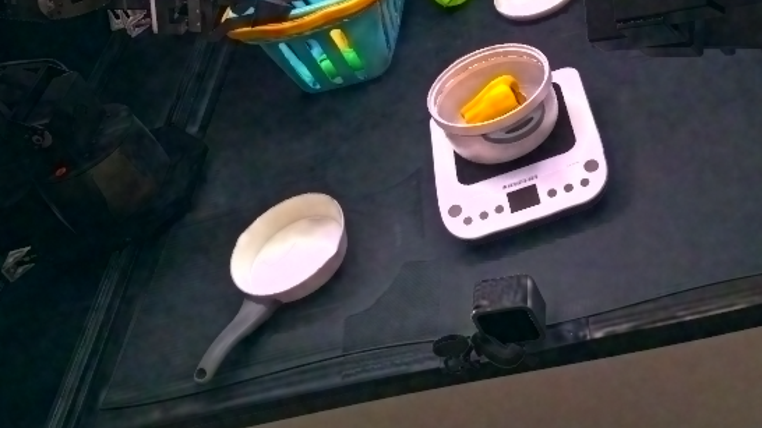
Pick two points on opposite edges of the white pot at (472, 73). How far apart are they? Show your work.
True span: about 10.7 cm
Opposite edges: (436, 124), (552, 86)
Span in pixels = sqrt((552 - 436)^2 + (124 - 86)^2) = 122 px
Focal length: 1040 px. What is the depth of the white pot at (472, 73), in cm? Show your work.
Depth = focal length * true span / span in pixels = 1040 * 10.7 / 122 = 91.2 cm
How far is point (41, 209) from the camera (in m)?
1.142
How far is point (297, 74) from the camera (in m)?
1.175
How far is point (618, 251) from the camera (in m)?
0.848
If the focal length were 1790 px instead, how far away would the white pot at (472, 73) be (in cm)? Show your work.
Depth = focal length * true span / span in pixels = 1790 * 10.7 / 122 = 157.0 cm
